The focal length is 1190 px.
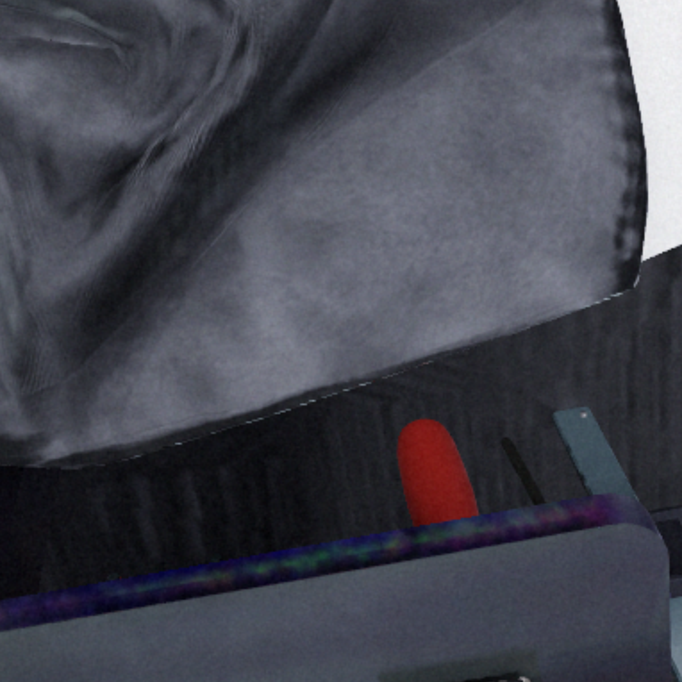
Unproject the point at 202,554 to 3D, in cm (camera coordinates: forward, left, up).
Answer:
(139.0, 16.3, -25.1)

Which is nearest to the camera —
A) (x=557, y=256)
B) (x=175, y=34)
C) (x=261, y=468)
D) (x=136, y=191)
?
(x=175, y=34)

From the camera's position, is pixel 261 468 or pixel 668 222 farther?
pixel 261 468

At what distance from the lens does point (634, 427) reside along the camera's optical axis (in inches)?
53.50

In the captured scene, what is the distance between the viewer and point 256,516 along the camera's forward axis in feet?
4.50

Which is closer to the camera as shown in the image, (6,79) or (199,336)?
(6,79)

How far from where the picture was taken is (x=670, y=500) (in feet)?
4.64

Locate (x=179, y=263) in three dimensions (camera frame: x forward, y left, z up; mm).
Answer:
(394, 54, 26)

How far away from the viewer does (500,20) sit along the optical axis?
366 millimetres

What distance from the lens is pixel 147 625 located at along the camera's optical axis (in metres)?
0.35

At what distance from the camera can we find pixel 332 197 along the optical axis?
15.37 inches

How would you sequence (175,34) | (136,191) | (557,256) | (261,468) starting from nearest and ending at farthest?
(175,34) → (136,191) → (557,256) → (261,468)

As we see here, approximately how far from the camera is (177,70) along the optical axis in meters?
0.36

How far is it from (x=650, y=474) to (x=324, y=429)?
1.265ft

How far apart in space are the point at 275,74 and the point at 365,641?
0.574ft

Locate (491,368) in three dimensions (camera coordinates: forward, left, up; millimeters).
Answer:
(1303, -162, -30)

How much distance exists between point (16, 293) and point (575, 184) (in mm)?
187

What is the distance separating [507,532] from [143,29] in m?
0.18

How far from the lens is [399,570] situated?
1.155ft

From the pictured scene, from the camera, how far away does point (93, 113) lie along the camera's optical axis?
36.3cm

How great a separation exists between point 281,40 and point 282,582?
161 millimetres

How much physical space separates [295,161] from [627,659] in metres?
0.19

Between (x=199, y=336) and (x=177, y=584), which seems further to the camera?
(x=199, y=336)
